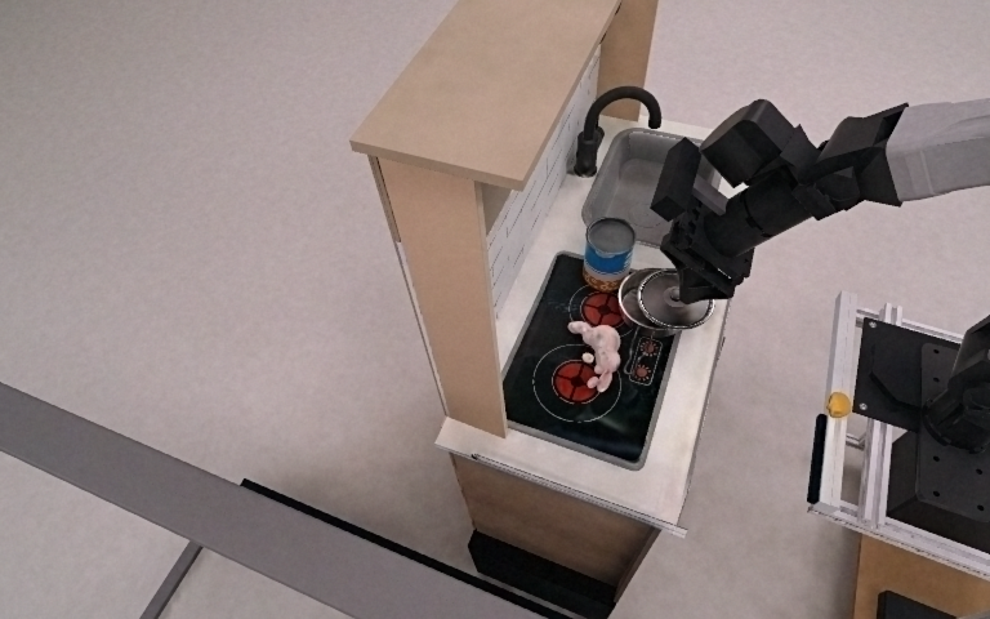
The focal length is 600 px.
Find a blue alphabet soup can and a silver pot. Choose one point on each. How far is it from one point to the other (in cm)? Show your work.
Blue alphabet soup can: pixel (593, 265), depth ≈ 78.0 cm
Silver pot: pixel (630, 288), depth ≈ 81.0 cm
Offset across the image ≈ 6.3 cm
Depth offset = 81.0 - 78.0 = 3.0 cm
Distance = √(offset across the image² + depth offset²) = √(6.3² + 3.0²) = 7.0 cm
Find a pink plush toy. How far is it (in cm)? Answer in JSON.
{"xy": [603, 339], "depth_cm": 73.6}
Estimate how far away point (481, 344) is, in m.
0.534
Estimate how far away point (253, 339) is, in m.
1.629
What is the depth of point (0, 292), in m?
1.780
